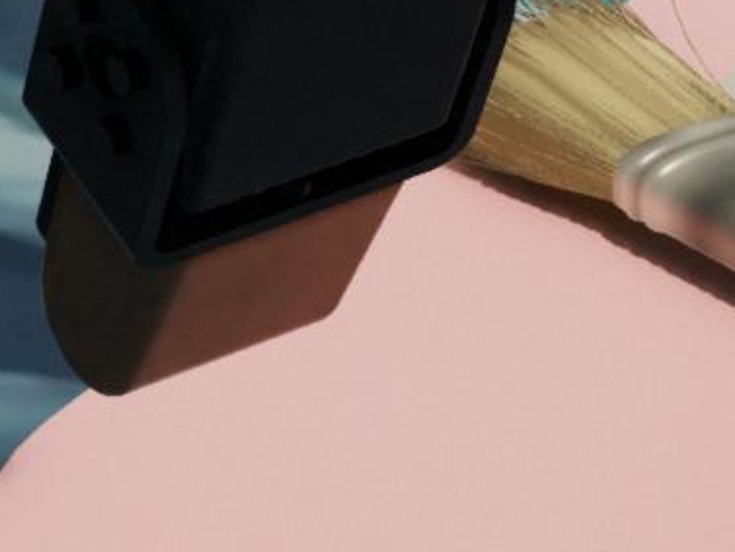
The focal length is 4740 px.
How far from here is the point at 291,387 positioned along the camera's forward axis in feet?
1.93

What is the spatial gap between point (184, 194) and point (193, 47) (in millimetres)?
17

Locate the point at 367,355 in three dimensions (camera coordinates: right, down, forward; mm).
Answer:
(0, 10, 596)

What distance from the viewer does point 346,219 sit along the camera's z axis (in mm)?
420

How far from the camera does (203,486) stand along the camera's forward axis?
56.4cm

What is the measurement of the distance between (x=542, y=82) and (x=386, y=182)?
0.723 feet

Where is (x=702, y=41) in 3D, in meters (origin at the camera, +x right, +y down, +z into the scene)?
(0.049, -0.034, 0.688)

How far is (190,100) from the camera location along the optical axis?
1.290 ft

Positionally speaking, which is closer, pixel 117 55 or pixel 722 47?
pixel 117 55

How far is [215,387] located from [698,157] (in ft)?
0.25

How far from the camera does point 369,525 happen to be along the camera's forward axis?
556 millimetres

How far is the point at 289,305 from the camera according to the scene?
43.1 cm

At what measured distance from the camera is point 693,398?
586 millimetres

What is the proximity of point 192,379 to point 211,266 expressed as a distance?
17.7 centimetres

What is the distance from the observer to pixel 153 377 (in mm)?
428

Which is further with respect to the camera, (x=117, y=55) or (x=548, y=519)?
(x=548, y=519)

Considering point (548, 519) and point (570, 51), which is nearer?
point (548, 519)
